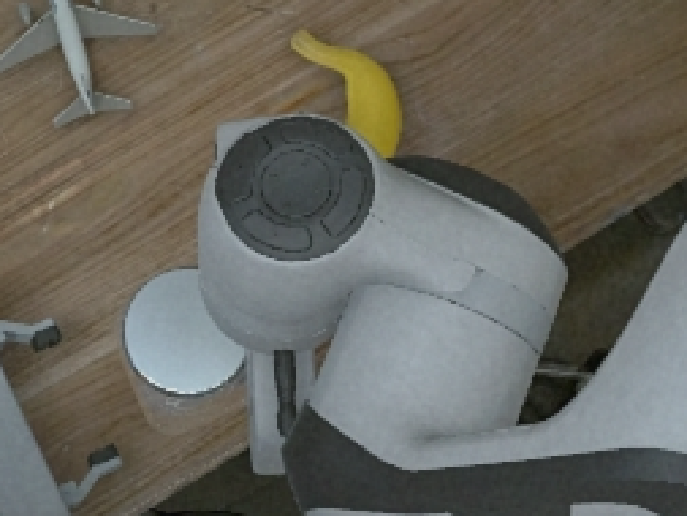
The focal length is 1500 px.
Along the camera's viewing axis, the yellow banana at (378,101) is 1102 mm out.
Point (628,416) appears at a camera distance of 542 mm.
The actual distance between the white toy airplane at (33,42) and the yellow banana at (378,101) is close to 261 mm.
Going straight from point (319,441) to point (384,357) covers 48 mm.
Checking point (313,294) against the white toy airplane at (33,42), the one with less depth is point (313,294).
Seen from the camera, of point (577,362) and point (319,441) the further one is point (577,362).
